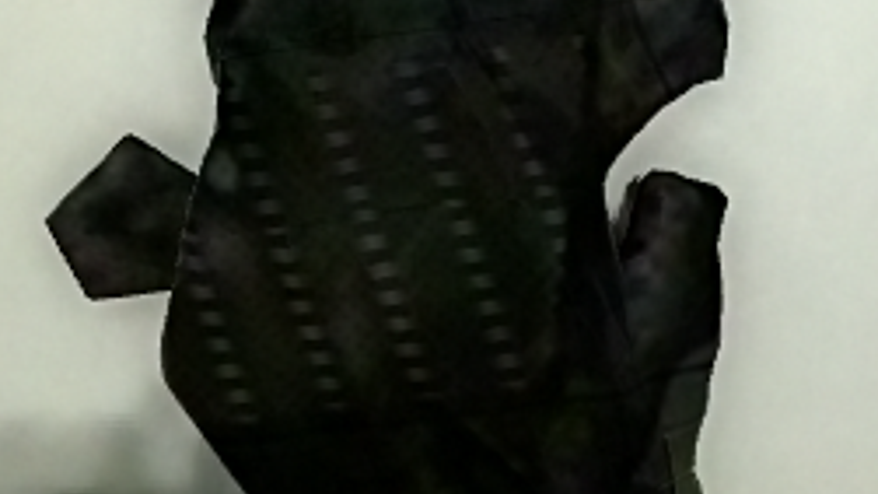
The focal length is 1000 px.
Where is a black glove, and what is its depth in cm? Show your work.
Location: (372, 169)
Edges: (63, 196), (723, 220)
Size in the image = √((723 - 63)² + (220 - 196)²) = 660 px
Physical size ≈ 13.3 cm
Distance = focal length · physical size / size in the image = 1000 · 13.3 / 660 = 20.2 cm
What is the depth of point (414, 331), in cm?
19.1
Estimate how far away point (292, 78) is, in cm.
18.7
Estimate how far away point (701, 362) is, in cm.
20.1
